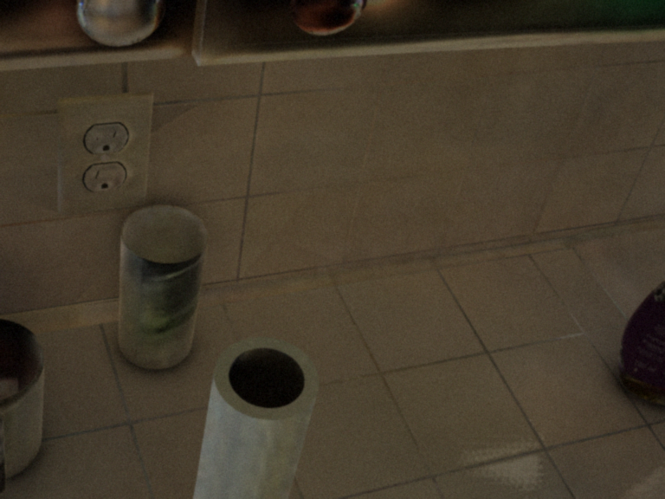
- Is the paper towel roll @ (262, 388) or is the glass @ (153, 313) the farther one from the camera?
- the glass
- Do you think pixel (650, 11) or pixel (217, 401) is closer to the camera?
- pixel (650, 11)
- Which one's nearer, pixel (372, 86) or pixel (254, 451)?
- pixel (254, 451)
